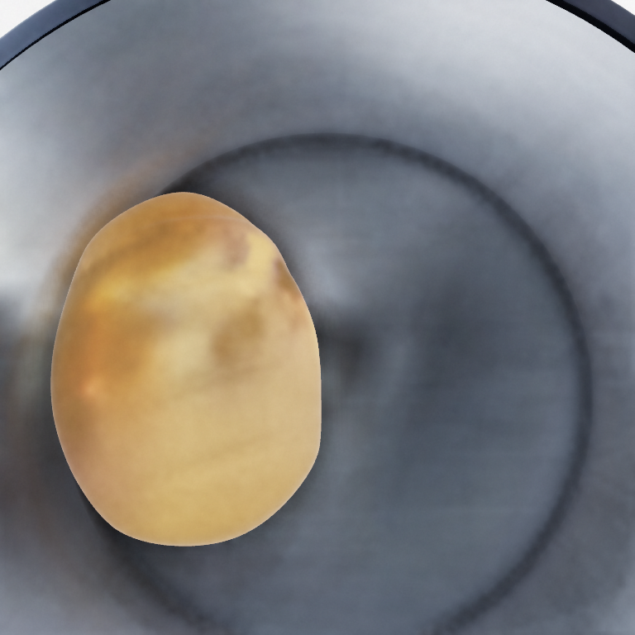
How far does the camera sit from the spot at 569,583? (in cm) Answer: 16.6 cm
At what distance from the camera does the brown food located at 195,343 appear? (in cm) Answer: 14.8 cm
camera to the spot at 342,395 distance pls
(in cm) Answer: 18.8 cm
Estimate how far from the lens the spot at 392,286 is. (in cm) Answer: 18.8 cm
